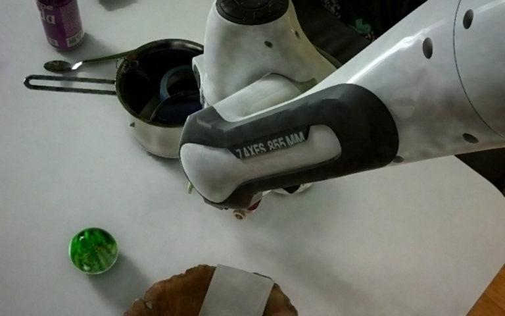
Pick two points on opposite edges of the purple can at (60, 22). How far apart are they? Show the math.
True size: about 6.6 cm
Endpoints: (42, 26), (80, 18)
Size in pixels = sqrt((80 - 42)^2 + (26 - 18)^2) = 39 px
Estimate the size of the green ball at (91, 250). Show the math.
True size: about 6.6 cm
Endpoints: (69, 250), (118, 250)
Size in pixels = 118 - 69 = 49 px
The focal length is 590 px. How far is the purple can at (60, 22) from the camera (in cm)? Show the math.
Depth = focal length * true size / size in pixels = 590 * 6.6 / 39 = 99.8 cm
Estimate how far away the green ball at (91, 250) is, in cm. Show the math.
Depth = focal length * true size / size in pixels = 590 * 6.6 / 49 = 79.5 cm
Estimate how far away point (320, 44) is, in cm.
139.8
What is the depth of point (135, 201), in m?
0.910
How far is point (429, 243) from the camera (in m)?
0.913
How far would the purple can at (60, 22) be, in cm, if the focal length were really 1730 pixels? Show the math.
Depth = focal length * true size / size in pixels = 1730 * 6.6 / 39 = 292.8 cm
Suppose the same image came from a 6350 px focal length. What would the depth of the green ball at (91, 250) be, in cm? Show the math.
Depth = focal length * true size / size in pixels = 6350 * 6.6 / 49 = 855.3 cm
